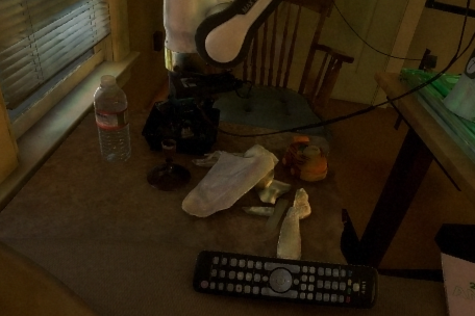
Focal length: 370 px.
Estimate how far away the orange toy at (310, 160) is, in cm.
91.3
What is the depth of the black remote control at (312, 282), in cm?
43.0
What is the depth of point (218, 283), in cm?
42.3
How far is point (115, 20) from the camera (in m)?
1.231
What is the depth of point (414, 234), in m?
1.650
